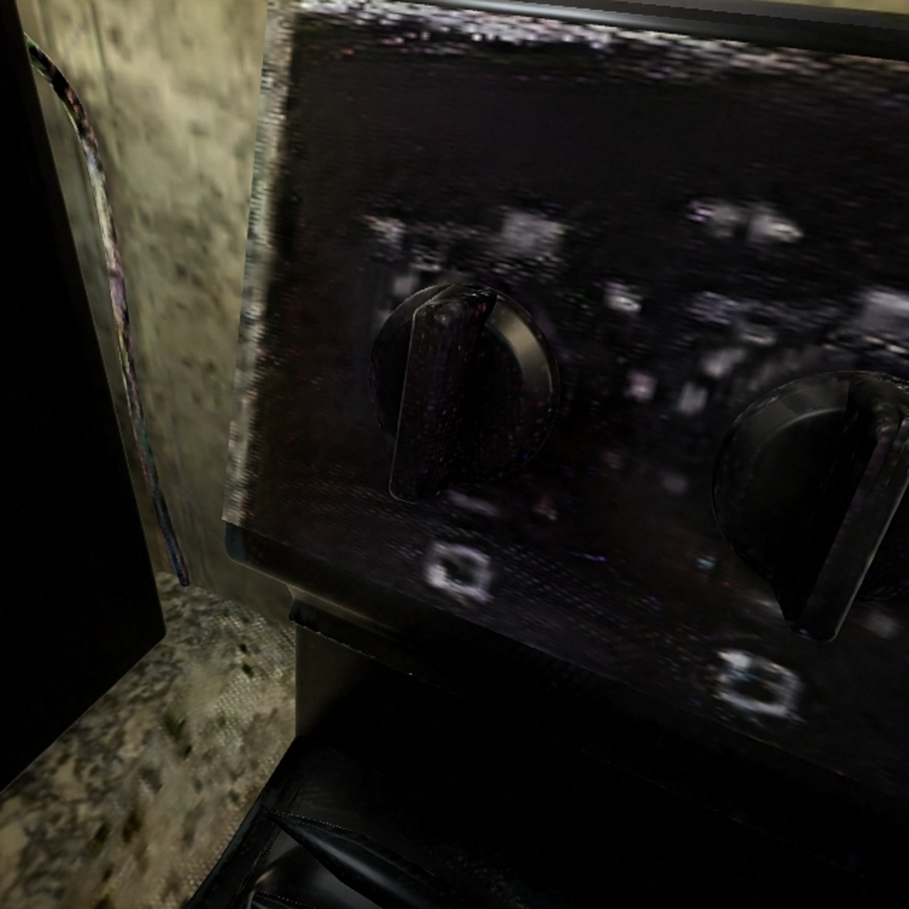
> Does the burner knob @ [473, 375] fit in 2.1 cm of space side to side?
No
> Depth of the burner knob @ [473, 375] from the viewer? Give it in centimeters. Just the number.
13.9
